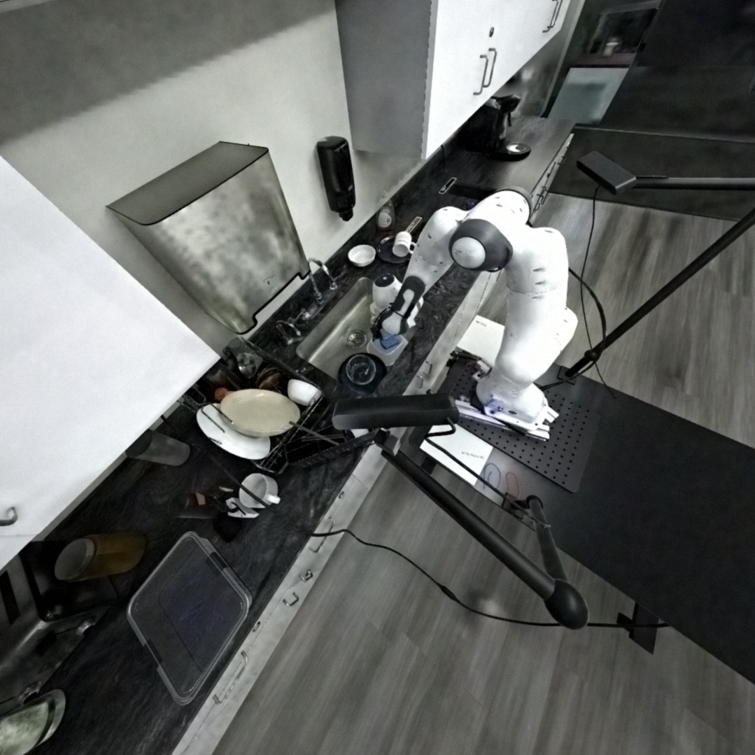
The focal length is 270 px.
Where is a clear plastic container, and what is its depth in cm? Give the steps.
Position in the image: (202, 585)
Edge pixels: (144, 582), (226, 648)
Size in the image = sqrt((226 - 144)**2 + (648 - 582)**2) = 105 px
True size ~ 27.2 cm
Distance = focal length * true size / size in the image = 270 * 27.2 / 105 = 69.9 cm
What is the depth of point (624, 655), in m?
1.109
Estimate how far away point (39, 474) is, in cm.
41.4
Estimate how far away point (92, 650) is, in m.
0.701
